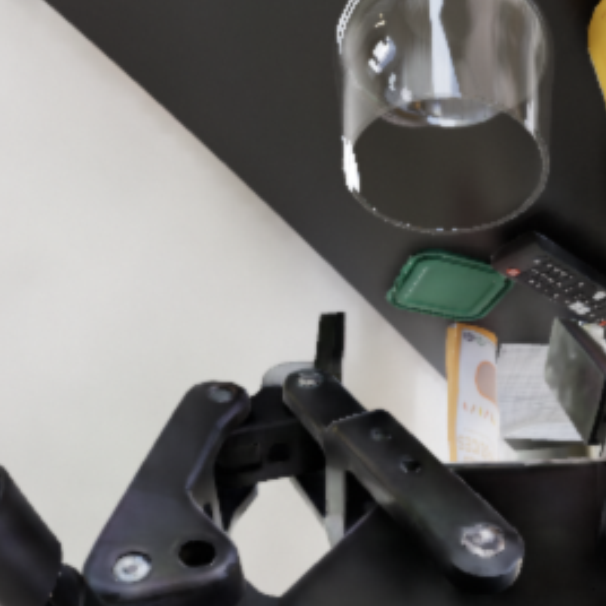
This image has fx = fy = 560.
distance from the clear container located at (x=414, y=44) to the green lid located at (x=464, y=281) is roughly two hundred eighty-four millimetres
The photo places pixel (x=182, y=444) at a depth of ninety-eight millimetres.
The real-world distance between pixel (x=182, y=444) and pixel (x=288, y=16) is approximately two hundred twenty-four millimetres.
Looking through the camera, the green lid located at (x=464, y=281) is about four hundred twenty-five millimetres away.
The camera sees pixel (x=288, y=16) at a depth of two hundred fifty millimetres.
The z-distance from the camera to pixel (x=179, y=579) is sixty-nine millimetres.
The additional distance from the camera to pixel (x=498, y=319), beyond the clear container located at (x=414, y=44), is three hundred sixteen millimetres.
